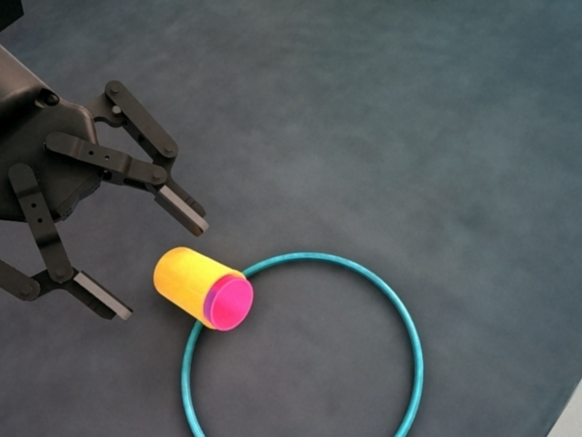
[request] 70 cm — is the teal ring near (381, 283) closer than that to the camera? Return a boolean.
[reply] True
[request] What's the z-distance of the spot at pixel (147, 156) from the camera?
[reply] 41.9 cm.
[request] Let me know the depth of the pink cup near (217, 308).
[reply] 31.8 cm.
